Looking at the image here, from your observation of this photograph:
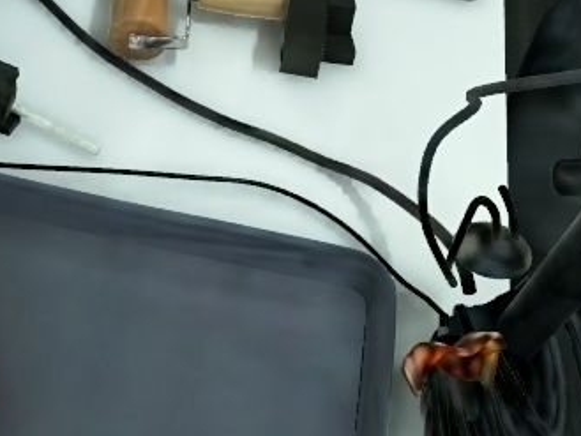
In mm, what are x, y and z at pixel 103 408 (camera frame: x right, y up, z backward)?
(-96, -98, -436)

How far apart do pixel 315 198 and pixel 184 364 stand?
15.0 centimetres

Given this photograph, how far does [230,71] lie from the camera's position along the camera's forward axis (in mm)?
617

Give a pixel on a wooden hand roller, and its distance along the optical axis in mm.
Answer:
(306, 25), 602 mm

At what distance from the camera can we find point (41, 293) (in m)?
0.471

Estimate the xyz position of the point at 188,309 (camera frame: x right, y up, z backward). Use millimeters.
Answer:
(-58, -52, -481)

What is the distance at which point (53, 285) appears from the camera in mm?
476

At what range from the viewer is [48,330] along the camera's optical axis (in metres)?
0.458

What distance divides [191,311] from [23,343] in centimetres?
9.3

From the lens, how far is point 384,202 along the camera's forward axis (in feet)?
1.840

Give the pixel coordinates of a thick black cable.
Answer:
[99,52]

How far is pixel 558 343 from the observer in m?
0.494

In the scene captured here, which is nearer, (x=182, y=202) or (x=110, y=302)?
(x=110, y=302)

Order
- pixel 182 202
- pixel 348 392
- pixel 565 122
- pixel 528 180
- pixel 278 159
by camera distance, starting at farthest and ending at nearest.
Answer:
pixel 565 122, pixel 528 180, pixel 278 159, pixel 182 202, pixel 348 392

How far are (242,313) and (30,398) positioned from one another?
12.5 centimetres

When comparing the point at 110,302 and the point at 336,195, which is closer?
the point at 110,302

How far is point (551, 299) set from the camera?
0.399 meters

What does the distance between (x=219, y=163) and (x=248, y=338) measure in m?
0.134

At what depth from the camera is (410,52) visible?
664mm
